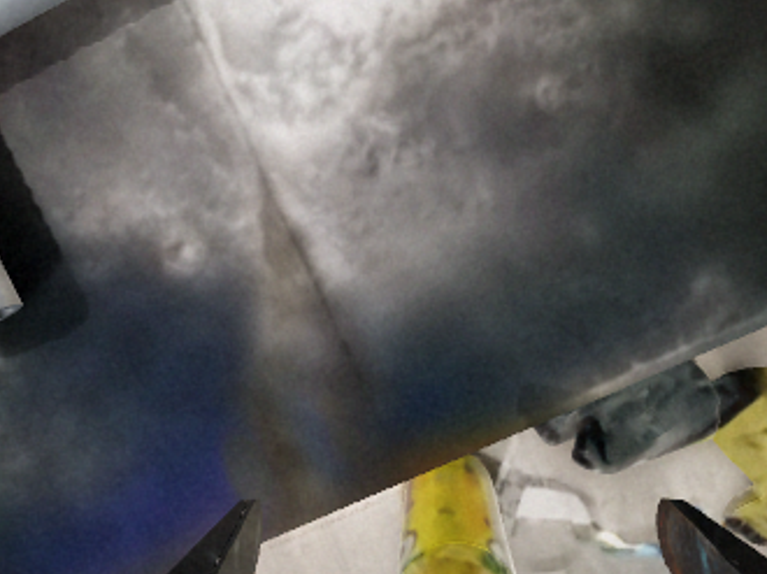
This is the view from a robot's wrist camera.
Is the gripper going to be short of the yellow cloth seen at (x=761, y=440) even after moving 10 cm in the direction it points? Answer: yes
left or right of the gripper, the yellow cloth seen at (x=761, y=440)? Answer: right
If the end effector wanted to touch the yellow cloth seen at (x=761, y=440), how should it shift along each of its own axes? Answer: 23.6 cm to the right, 17.3 cm down and 30.4 cm forward
